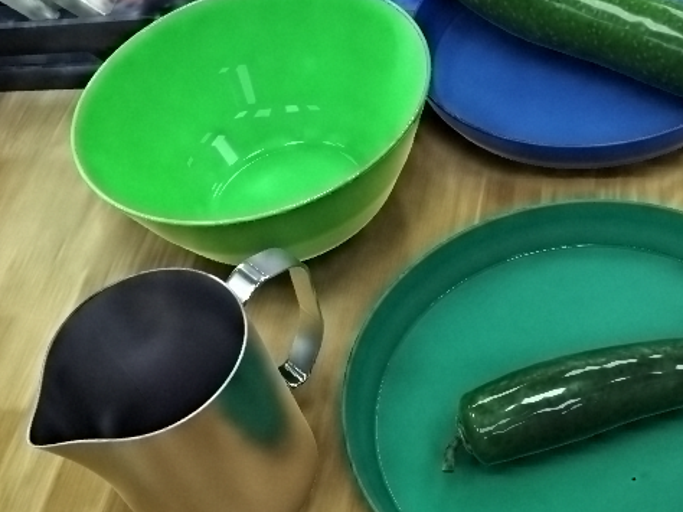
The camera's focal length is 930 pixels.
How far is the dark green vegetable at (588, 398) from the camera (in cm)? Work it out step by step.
Actual size ≈ 3.0 cm
Opposite edges: (575, 353), (599, 432)
Apparent size = sqrt((599 - 575)^2 + (432 - 353)^2) = 83 px
Distance from the camera = focal length * actual size / apparent size = 930 * 3.0 / 83 = 33.6 cm
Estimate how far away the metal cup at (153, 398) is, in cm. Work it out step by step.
Actual size ≈ 8.7 cm
Opposite edges: (37, 394), (297, 405)
Apparent size = sqrt((297 - 37)^2 + (405 - 394)^2) = 260 px
Distance from the camera = focal length * actual size / apparent size = 930 * 8.7 / 260 = 31.1 cm
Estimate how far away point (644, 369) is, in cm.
33.7
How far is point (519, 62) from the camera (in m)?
0.485
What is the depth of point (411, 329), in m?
0.398
